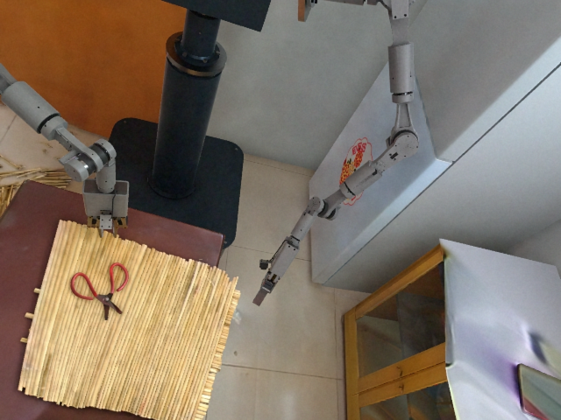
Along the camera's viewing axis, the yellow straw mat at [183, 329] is 1.073 m out.
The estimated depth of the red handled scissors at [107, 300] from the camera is 1.041 m.
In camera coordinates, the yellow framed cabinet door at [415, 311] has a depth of 1.253 m.
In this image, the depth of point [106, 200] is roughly 0.943 m.
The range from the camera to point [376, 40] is 1.533 m.
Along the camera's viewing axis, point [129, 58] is 1.491 m out.
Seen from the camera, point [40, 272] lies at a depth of 1.053 m.
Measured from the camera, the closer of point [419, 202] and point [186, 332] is point [186, 332].
